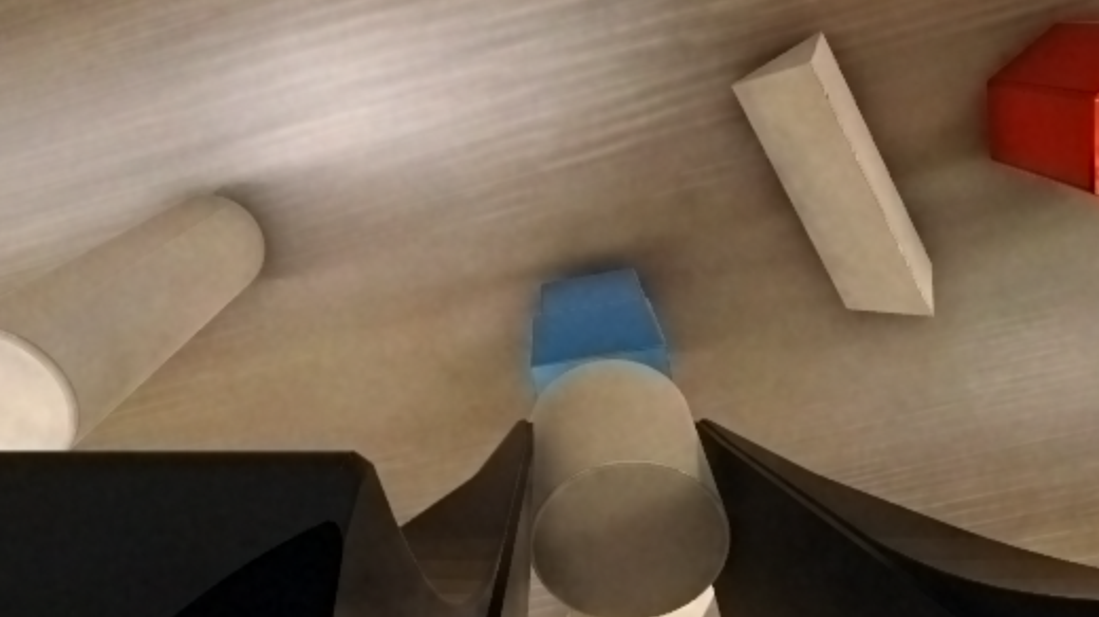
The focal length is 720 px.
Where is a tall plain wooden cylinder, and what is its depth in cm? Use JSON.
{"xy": [58, 379], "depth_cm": 12.1}
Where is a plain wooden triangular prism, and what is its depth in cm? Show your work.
Location: (865, 214)
Edges: (775, 57), (904, 314)
Apparent size = √((904 - 775)² + (314 - 57)²) = 288 px
Real size ≈ 7.8 cm
Depth = focal length · real size / apparent size = 720 · 7.8 / 288 = 19.5 cm
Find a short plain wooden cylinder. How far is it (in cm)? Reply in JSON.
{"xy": [616, 495], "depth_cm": 10.2}
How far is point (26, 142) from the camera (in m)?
0.199
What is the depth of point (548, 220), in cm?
20.6
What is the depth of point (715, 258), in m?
0.209
